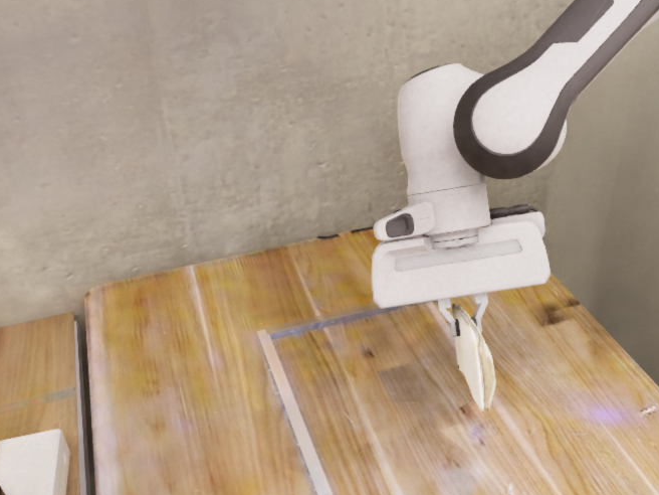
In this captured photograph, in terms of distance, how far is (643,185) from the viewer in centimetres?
144.5

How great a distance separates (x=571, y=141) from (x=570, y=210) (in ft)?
0.518

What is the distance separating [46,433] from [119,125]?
45.1 cm

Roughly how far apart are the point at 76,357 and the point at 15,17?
500mm

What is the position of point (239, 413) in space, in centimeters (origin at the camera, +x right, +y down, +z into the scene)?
(-12.0, 22.2, 94.3)

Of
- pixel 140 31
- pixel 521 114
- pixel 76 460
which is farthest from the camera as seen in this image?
pixel 140 31

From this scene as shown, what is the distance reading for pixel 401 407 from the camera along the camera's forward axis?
3.064 ft

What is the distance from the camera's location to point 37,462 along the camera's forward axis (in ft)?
2.912

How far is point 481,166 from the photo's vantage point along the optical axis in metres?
0.679

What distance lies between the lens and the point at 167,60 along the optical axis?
41.10 inches

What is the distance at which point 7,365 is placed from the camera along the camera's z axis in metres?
1.112

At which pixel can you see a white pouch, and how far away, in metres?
(483, 388), 0.692 metres

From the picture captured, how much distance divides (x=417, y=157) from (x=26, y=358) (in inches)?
28.53

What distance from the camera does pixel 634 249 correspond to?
1.538 m

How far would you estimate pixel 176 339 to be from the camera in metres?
1.073

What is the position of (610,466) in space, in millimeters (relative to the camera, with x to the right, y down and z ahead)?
(341, 265, 837)

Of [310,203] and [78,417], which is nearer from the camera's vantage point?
[78,417]

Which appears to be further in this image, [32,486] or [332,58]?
[332,58]
